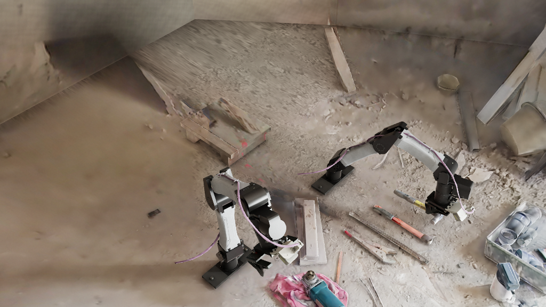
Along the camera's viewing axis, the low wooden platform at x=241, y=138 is 255 cm out.
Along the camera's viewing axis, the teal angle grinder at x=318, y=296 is 199 cm out.
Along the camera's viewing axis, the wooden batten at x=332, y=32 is 330 cm out.
